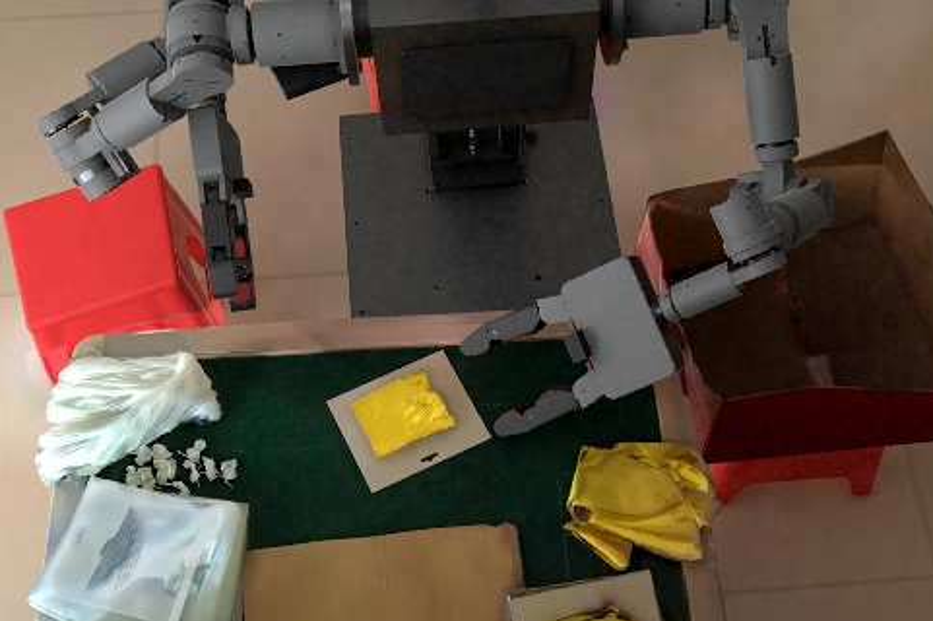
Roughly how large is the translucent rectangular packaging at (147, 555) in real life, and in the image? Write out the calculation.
Actual size ≈ 19.1 cm
Edge pixels: (66, 533), (195, 569)
Size in pixels = sqrt((195 - 66)^2 + (569 - 533)^2) = 134 px
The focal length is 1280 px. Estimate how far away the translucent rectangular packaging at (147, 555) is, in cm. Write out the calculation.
Distance = focal length * actual size / size in pixels = 1280 * 19.1 / 134 = 182.4 cm
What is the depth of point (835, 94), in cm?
314.0
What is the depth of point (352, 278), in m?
2.39
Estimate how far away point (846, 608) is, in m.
2.54
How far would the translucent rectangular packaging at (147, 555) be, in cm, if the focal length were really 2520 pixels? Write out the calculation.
Distance = focal length * actual size / size in pixels = 2520 * 19.1 / 134 = 359.2 cm
